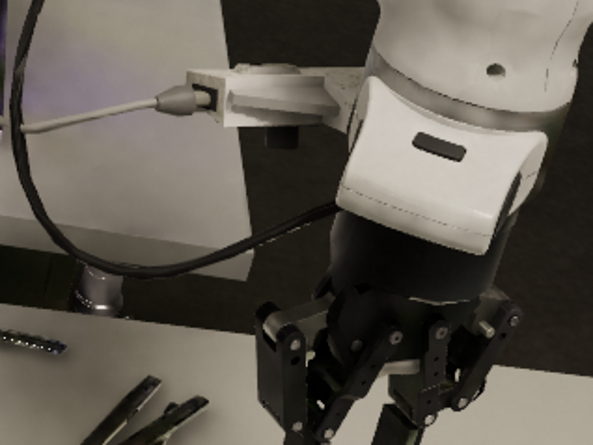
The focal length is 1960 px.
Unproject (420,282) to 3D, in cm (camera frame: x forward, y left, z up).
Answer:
(83.7, -5.3, -2.5)

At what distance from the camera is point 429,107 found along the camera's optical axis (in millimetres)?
795

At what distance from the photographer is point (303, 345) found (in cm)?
84.8

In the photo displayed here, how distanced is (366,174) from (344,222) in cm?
8.6

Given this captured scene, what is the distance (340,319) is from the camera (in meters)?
0.854

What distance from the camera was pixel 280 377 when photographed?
85.5 centimetres

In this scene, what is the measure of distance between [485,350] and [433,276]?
0.092 m

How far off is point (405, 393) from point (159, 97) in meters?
0.185

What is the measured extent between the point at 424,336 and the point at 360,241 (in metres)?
0.066

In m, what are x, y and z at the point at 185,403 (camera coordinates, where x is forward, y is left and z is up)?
(1.152, 0.065, -0.107)

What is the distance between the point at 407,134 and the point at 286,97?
0.094 meters

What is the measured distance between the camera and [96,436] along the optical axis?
1114 mm

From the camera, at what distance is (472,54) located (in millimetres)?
785

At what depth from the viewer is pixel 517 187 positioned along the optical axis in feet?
2.609

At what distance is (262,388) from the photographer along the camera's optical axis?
2.884ft

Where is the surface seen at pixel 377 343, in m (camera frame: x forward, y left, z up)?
(0.864, -0.036, -0.053)

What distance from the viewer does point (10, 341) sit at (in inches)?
45.86

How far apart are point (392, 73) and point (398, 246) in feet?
0.250
